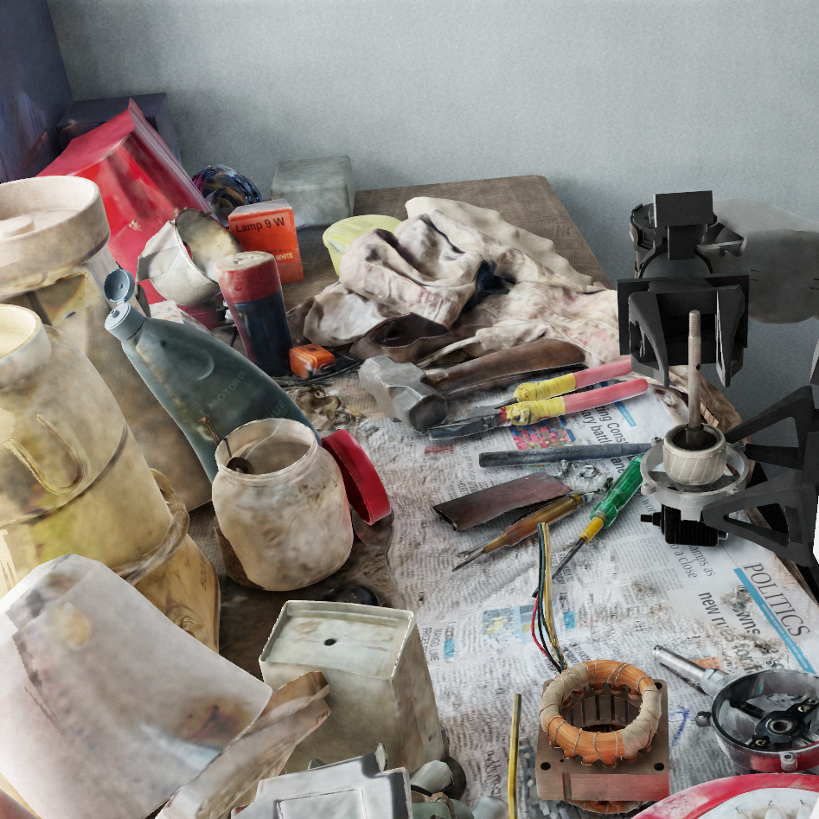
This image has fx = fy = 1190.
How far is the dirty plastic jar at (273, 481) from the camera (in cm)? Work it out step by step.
Physical size ≈ 12.8 cm
Opposite edges: (260, 419), (296, 588)
Size in the image = √((296 − 260)² + (588 − 419)²) = 173 px
Depth = focal length × physical size / size in the image = 1190 × 12.8 / 173 = 88.0 cm
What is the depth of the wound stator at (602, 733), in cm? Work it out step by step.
Physical size ≈ 8.6 cm
Opposite edges: (602, 660), (602, 813)
Size in the image = 813 − 660 = 153 px
Depth = focal length × physical size / size in the image = 1190 × 8.6 / 153 = 66.9 cm
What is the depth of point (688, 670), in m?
0.75
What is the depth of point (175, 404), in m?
0.87
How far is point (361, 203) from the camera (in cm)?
156.4
